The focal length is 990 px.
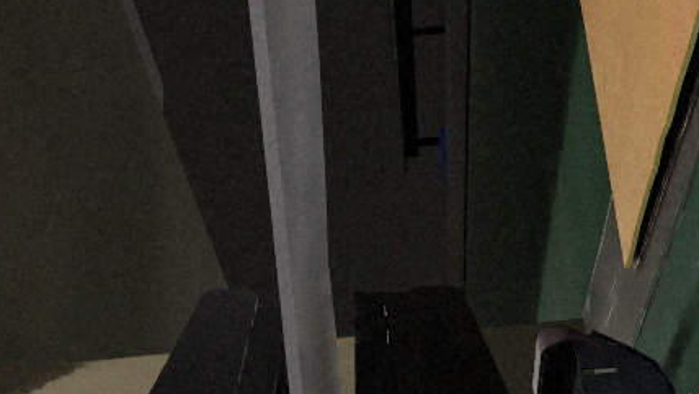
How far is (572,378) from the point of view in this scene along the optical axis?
0.465 m

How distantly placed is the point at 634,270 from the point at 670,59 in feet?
0.516

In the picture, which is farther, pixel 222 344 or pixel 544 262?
pixel 544 262

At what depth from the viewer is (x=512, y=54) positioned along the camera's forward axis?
1.018 metres

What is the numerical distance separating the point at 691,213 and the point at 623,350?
65 millimetres

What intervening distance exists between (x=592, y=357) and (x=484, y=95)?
92.0cm

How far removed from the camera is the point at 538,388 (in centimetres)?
46.8

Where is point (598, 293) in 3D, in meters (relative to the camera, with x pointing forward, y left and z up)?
(0.626, -0.156, -0.060)

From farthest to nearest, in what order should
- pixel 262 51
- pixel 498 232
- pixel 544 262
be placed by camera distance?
pixel 498 232 > pixel 544 262 > pixel 262 51

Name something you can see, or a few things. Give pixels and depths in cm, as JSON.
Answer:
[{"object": "tan cardboard sheet", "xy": [631, 40], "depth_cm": 47.9}]

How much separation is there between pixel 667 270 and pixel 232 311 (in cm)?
43.3

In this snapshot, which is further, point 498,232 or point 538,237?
point 498,232

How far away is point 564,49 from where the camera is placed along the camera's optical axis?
0.739m

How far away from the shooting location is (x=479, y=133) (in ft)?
4.691

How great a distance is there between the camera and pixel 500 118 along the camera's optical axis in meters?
1.165

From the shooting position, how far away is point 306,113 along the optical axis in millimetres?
53

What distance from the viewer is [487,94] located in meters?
1.276

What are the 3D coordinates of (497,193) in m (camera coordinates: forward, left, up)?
(1.276, -0.189, 0.004)
